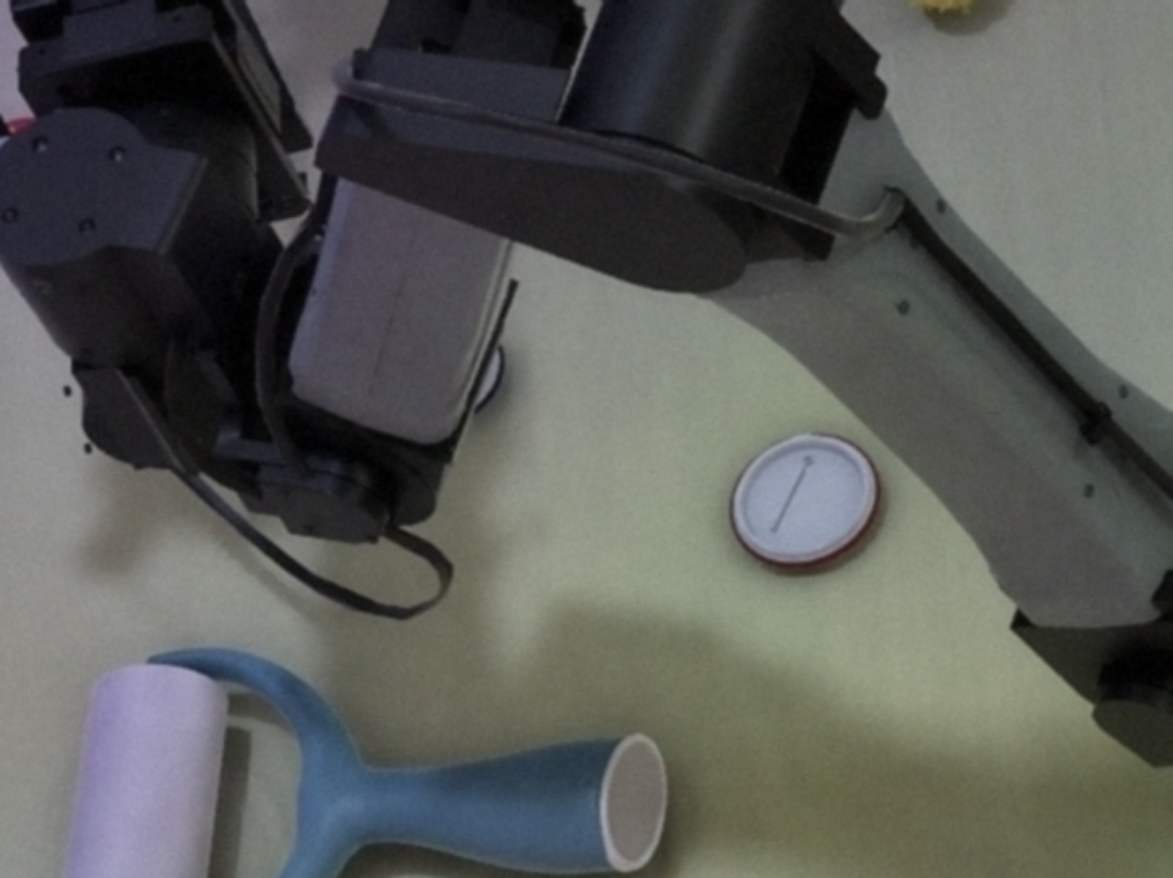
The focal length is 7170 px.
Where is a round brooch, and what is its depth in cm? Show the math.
Pixel: (783, 511)
Endpoints: (751, 554), (858, 447)
Size in pixels = sqrt((858 - 751)^2 + (554 - 447)^2) = 151 px
Actual size: about 5.0 cm
Depth = focal length * actual size / size in pixels = 7170 * 5.0 / 151 = 237.4 cm
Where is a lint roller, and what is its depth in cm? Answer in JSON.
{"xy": [482, 818], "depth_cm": 228.6}
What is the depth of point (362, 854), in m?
2.333
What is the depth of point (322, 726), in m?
2.328
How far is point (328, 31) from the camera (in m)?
2.503
